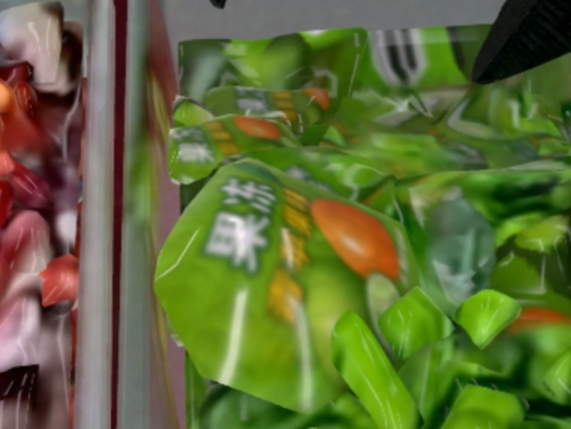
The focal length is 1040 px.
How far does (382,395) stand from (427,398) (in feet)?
0.084

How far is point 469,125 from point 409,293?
151mm

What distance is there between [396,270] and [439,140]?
12.2 cm

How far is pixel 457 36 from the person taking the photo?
553 millimetres

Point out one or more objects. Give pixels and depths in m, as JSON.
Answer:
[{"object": "green jelly packet", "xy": [212, 84], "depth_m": 0.536}, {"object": "green snack packet", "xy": [252, 245], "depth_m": 0.392}]

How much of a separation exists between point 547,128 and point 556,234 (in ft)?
0.382

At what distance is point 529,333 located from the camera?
16.10 inches

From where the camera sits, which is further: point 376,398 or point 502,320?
point 502,320

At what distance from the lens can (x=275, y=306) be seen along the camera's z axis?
383 mm

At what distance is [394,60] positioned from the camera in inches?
21.48

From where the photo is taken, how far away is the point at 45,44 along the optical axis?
19.12 inches

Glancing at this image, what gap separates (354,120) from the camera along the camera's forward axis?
52.7 cm

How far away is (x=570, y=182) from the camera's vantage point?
456mm

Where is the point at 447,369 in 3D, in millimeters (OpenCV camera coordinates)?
(60, 58, 395)

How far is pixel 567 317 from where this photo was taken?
16.30 inches

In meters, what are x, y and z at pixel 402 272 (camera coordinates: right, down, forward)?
(0.046, 0.023, 0.419)

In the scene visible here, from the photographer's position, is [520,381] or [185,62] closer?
[520,381]

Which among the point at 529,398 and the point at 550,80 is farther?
the point at 550,80
